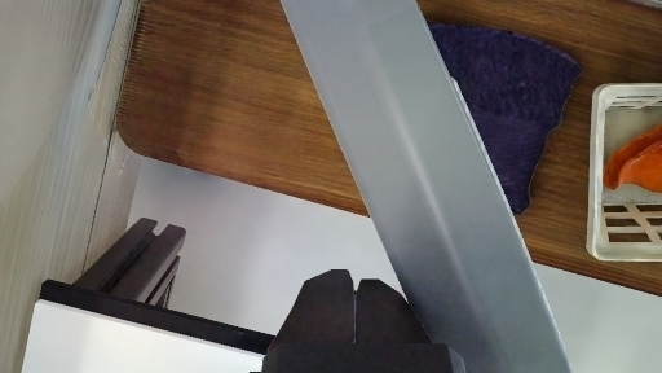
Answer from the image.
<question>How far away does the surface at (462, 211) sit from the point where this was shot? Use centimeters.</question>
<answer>15.3cm.</answer>
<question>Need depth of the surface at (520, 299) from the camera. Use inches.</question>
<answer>6.2in.</answer>
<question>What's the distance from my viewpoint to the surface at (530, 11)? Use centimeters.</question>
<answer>47.6cm.</answer>
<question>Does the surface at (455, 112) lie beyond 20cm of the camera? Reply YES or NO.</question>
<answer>NO.</answer>
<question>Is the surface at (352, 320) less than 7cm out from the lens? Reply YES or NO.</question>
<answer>NO.</answer>
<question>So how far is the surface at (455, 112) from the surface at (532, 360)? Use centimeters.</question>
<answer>5.4cm.</answer>
